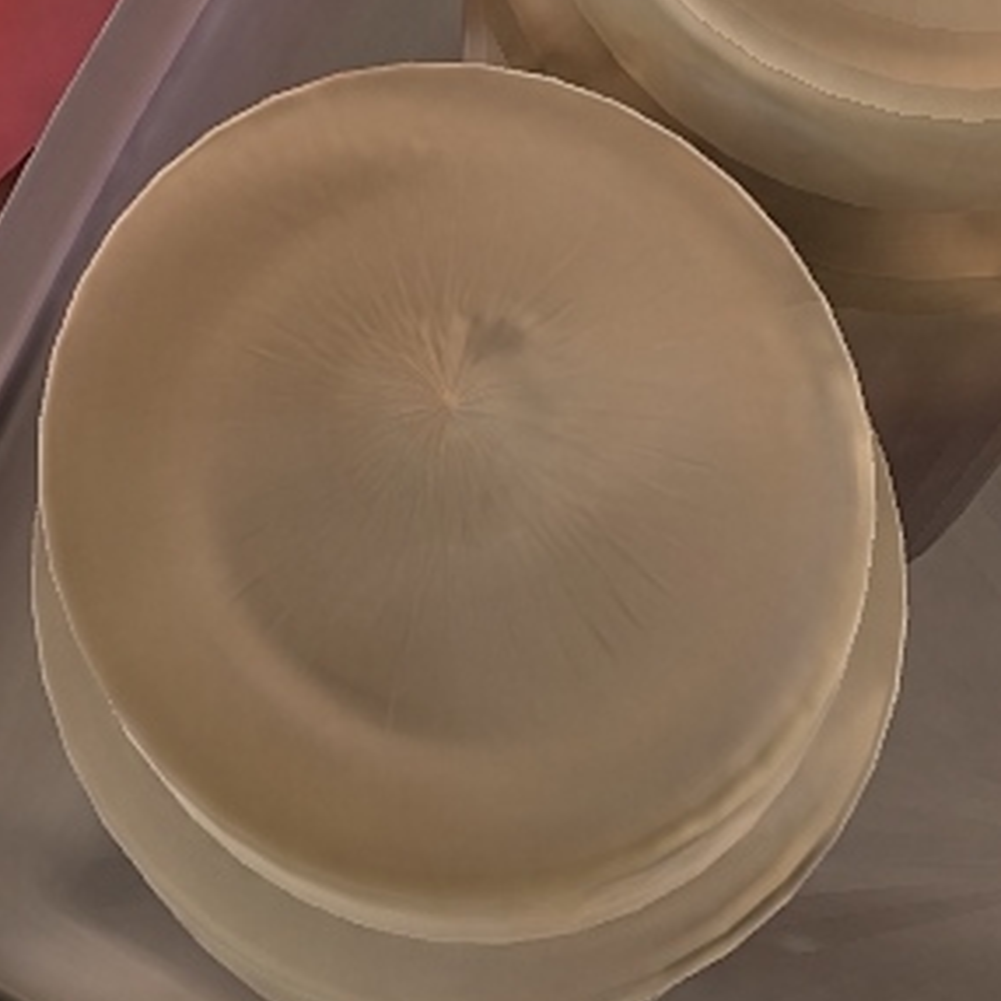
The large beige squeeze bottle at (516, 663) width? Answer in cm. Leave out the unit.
6.2

